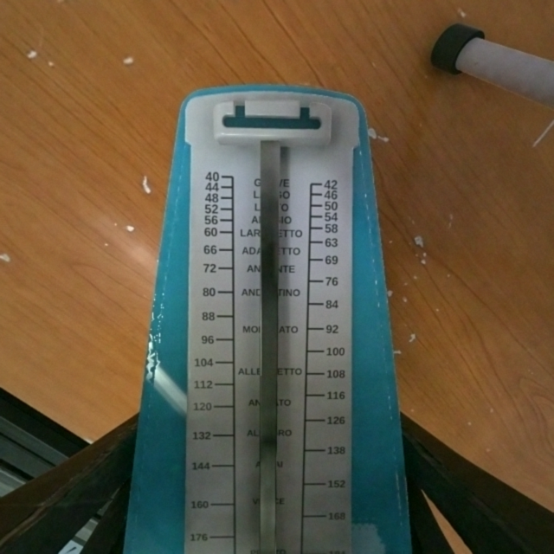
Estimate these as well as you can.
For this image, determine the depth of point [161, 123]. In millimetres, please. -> 141 millimetres
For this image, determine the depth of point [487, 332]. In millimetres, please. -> 187 millimetres
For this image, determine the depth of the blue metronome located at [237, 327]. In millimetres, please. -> 48 millimetres
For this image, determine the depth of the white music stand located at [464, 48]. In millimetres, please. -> 119 millimetres
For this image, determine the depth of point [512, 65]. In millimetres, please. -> 104 millimetres
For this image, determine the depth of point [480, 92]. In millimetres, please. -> 144 millimetres
